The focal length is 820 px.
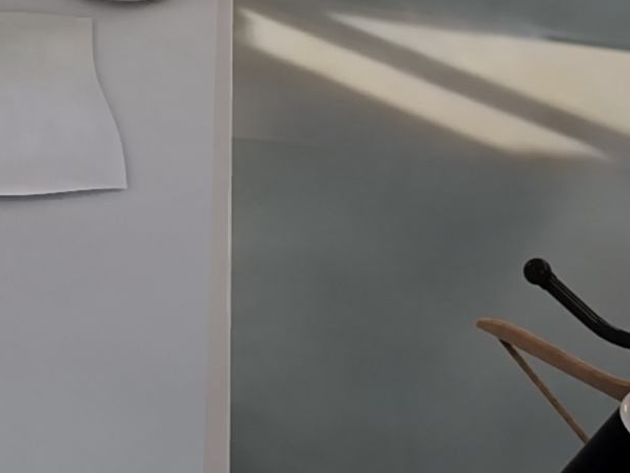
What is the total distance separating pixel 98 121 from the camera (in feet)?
1.621

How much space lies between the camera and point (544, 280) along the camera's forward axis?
649mm

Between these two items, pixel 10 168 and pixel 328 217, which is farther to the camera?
pixel 328 217

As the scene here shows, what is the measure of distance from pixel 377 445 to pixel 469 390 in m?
0.280

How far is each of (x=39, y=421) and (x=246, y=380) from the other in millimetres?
1454

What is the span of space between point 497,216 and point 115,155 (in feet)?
6.423

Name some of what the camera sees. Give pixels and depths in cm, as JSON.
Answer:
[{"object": "white sheet", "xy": [4, 101], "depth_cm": 48.8}]

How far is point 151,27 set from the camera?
577 mm

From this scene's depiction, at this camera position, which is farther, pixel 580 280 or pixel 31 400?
pixel 580 280

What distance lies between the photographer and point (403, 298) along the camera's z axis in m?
2.048

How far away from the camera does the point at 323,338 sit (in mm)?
1915

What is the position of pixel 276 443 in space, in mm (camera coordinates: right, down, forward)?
(-81, 428, 1705)

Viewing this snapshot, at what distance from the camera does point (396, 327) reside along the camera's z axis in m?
1.981

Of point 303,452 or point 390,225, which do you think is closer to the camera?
point 303,452

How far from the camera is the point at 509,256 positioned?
7.315ft

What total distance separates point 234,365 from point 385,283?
0.468 m

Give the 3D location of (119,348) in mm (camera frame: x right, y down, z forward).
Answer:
(-94, 54, 392)

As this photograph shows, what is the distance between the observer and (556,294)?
65.2 centimetres
